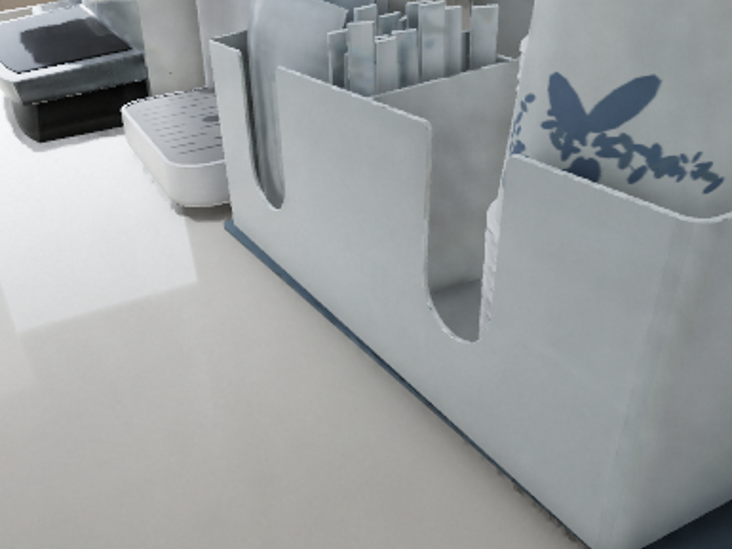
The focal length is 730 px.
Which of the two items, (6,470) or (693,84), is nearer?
(693,84)

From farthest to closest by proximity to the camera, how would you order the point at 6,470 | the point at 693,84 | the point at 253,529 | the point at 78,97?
the point at 78,97, the point at 6,470, the point at 253,529, the point at 693,84

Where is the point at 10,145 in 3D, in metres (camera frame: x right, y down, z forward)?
(-0.306, -0.113, 0.588)

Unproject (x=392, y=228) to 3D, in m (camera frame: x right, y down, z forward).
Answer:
(0.008, -0.016, 0.266)

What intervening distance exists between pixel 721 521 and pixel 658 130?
12.0 centimetres

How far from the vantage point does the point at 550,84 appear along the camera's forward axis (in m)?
0.199

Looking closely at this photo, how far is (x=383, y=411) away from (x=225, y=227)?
184 mm

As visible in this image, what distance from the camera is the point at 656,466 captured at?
20.2 centimetres

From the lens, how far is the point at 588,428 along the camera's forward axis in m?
0.208

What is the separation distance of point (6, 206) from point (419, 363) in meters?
0.341

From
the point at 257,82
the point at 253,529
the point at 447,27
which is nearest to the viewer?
the point at 253,529

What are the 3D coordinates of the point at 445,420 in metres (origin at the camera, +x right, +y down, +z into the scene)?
(0.028, 0.054, 0.272)

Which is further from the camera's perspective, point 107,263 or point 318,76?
point 107,263

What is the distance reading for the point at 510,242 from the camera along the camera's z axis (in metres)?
0.214

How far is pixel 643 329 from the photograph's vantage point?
0.183m

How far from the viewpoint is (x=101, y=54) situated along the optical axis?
0.595 m

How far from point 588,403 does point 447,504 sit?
62 millimetres

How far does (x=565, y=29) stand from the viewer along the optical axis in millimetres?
192

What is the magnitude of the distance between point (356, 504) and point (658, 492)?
87mm

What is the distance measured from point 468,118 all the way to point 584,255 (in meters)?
0.131

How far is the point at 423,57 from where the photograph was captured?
11.71 inches

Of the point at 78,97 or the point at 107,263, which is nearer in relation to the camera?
the point at 107,263

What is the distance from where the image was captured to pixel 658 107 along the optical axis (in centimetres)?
18.8
